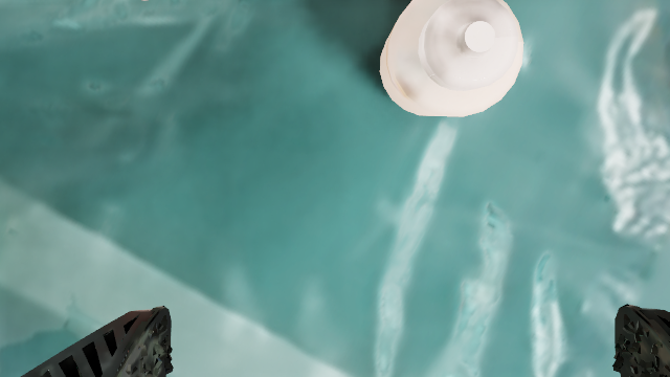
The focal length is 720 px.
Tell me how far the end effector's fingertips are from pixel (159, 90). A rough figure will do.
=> 7in
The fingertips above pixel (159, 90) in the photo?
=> no
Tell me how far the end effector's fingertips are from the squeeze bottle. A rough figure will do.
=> 3in
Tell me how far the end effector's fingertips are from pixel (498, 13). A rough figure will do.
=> 3in
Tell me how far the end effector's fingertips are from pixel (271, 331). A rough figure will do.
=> 7in
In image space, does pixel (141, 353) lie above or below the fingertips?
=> below
